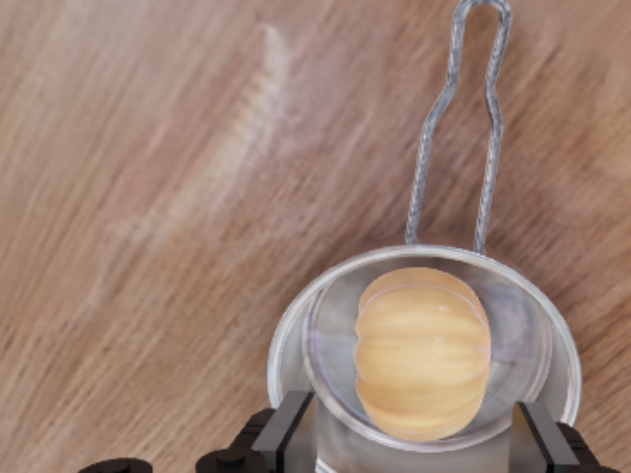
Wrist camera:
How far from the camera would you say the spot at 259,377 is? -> 0.231 m
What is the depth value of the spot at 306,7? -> 0.185 m
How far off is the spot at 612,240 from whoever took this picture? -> 0.187 m
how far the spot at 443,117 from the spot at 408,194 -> 0.026 m
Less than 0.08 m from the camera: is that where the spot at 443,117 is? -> Nope
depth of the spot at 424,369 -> 0.179 m
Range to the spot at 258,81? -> 0.195 m
